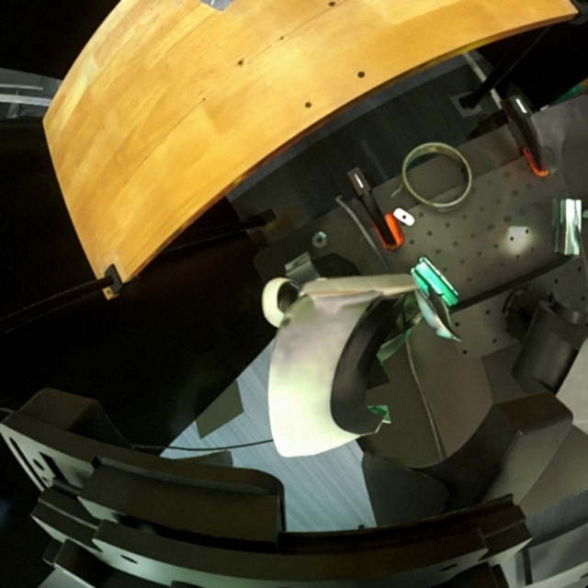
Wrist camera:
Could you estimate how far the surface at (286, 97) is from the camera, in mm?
approximately 314 mm
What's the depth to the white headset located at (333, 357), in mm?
approximately 192 mm
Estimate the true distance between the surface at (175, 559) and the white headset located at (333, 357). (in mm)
approximately 177 mm
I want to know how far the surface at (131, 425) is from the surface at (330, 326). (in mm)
approximately 521 mm
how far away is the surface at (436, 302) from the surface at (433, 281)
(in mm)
approximately 56 mm
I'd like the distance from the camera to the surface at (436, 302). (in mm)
approximately 268 mm
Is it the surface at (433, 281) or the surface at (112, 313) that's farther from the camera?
the surface at (112, 313)
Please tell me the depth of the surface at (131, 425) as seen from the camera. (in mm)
approximately 475 mm
